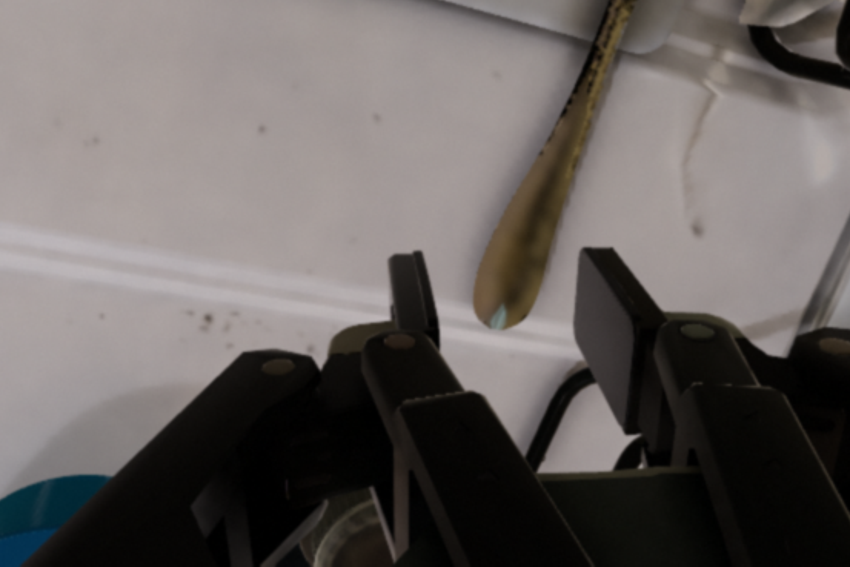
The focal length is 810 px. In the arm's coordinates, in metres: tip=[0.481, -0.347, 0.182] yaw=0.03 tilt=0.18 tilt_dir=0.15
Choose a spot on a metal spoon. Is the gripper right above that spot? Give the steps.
Metal spoon: pixel (521, 248)
Where the gripper would land: (399, 174)
Offset right in the image ≈ 0.039 m
Offset up in the image ≈ -0.026 m
Image right, in the arm's axes = (cos(yaw), sin(yaw)) = (cos(0.03), sin(0.03)) = (1.000, 0.030)
Image up, in the arm's axes = (-sin(yaw), cos(yaw)) = (-0.030, 1.000)
Move = offset right × image right + offset up × image up = 0.039 × (1.000, 0.030) + (-0.026) × (-0.030, 1.000) = (0.040, -0.025) m
Target = tip + move = (0.481, -0.347) + (0.040, -0.025) = (0.521, -0.372) m
Distance to move = √(0.040² + (-0.025)²) = 0.047 m
Lined up (within 0.02 m)? 0.047 ≥ 0.02, so no
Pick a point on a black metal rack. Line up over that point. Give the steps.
Black metal rack: pixel (586, 378)
Where the gripper would land: (399, 174)
Offset right in the image ≈ 0.075 m
Offset up in the image ≈ -0.091 m
Image right, in the arm's axes = (cos(yaw), sin(yaw)) = (cos(0.03), sin(0.03)) = (1.000, 0.030)
Image up, in the arm's axes = (-sin(yaw), cos(yaw)) = (-0.030, 1.000)
Move = offset right × image right + offset up × image up = 0.075 × (1.000, 0.030) + (-0.091) × (-0.030, 1.000) = (0.078, -0.089) m
Target = tip + move = (0.481, -0.347) + (0.078, -0.089) = (0.559, -0.436) m
Distance to move = √(0.078² + (-0.089)²) = 0.118 m
Lined up before moving (within 0.02 m)? 0.118 ≥ 0.02, so no
